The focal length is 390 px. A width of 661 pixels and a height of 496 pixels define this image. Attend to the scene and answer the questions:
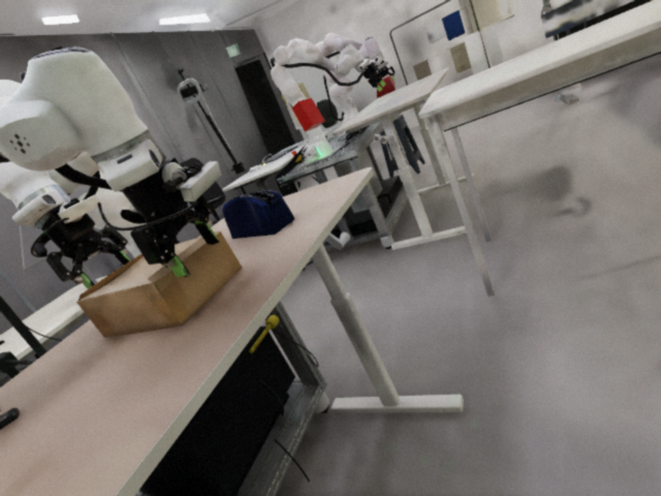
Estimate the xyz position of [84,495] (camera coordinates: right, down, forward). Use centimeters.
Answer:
(-23.8, 23.9, 37.8)

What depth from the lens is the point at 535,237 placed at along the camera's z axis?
209.5 centimetres

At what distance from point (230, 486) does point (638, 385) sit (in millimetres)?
1237

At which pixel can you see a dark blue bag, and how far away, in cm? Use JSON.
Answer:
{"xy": [250, 219], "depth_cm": 96.6}

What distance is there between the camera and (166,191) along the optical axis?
1.783 ft

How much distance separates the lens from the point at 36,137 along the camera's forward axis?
502mm

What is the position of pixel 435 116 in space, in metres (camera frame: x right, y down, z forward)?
(0.406, -0.510, 1.517)

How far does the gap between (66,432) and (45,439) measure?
0.034 meters

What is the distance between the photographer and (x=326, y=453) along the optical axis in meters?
1.421

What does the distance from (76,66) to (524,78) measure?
135.0cm

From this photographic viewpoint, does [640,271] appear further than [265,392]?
Yes

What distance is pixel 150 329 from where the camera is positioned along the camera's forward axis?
0.695 meters

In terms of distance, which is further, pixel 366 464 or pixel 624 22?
pixel 624 22

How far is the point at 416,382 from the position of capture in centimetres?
153.7

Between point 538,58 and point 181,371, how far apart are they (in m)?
1.674

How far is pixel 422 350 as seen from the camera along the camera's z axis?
5.524ft

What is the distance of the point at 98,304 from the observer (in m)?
0.717

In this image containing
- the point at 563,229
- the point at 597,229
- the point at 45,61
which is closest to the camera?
the point at 45,61
